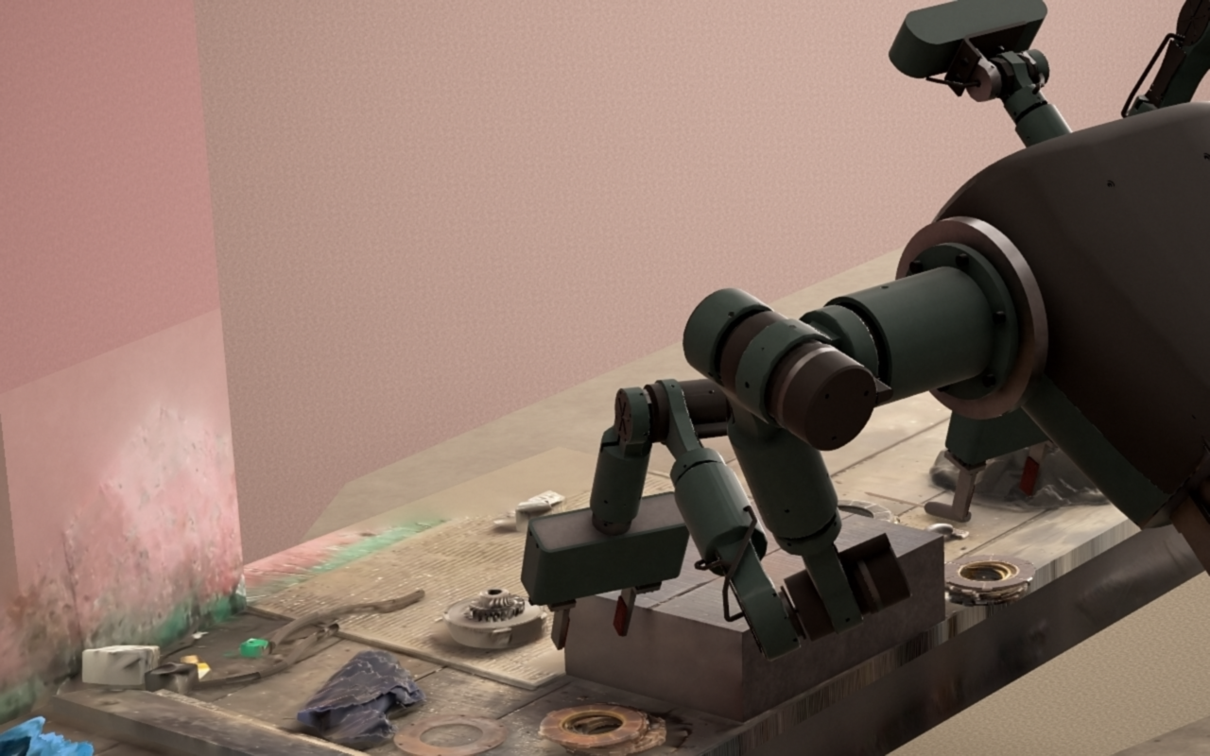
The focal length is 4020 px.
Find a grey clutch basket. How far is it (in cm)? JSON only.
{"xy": [489, 620], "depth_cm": 408.1}
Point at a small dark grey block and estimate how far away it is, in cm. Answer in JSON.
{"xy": [175, 681], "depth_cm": 398.4}
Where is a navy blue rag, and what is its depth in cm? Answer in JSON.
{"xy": [354, 715], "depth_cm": 387.4}
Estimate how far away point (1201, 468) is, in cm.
323.7
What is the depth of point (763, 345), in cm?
313.7
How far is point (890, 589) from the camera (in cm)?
340.9
